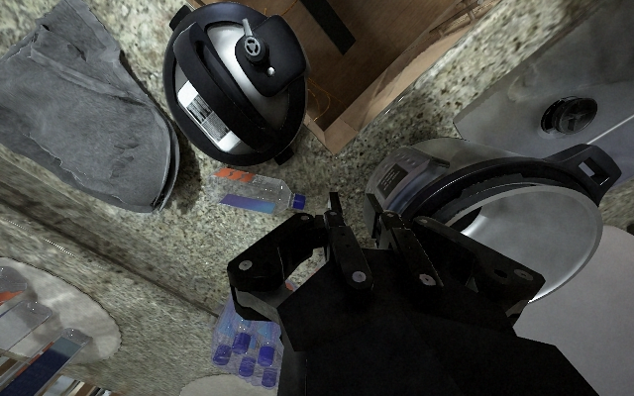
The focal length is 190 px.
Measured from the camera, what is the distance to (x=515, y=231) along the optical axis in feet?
0.980

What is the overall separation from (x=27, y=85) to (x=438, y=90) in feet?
2.211

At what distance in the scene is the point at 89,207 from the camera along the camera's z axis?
0.445m

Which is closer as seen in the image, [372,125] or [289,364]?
[289,364]

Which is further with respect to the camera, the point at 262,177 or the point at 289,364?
the point at 262,177

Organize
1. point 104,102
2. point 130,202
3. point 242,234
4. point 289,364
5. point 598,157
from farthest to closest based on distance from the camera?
point 242,234 → point 130,202 → point 104,102 → point 598,157 → point 289,364

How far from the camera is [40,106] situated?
33.3 centimetres

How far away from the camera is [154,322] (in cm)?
44.2

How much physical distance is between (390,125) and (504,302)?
33.7 centimetres

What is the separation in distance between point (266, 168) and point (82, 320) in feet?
1.763

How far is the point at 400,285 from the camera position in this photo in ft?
0.259

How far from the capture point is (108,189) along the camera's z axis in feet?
1.164

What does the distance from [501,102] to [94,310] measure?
1049 mm

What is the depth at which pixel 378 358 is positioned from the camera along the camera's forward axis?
3.7 cm

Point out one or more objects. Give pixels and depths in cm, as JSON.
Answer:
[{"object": "water bottle", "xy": [224, 185], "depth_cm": 35.4}, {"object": "cooker lid", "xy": [239, 84], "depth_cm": 28.7}, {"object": "black sink stopper", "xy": [566, 119], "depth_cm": 47.7}, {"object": "grey cloth", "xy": [45, 74], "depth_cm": 31.0}]

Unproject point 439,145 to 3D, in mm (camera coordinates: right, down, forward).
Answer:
(180, -78, 287)

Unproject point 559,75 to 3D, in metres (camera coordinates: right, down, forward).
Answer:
(0.565, -0.285, 0.455)

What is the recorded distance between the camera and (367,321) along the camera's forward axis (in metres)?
0.065
